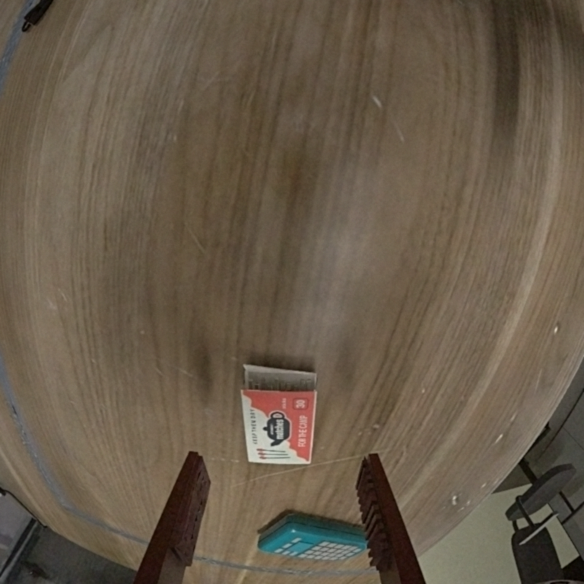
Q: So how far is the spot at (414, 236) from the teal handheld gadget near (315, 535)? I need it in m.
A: I get 0.220 m.
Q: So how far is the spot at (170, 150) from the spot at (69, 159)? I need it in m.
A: I get 0.061 m.
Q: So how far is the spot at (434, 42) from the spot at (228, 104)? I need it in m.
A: I get 0.103 m.
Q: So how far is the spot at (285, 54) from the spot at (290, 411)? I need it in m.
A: I get 0.162 m.
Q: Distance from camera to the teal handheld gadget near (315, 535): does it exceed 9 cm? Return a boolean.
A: true
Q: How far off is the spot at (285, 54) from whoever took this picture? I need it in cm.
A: That's 9.3 cm.
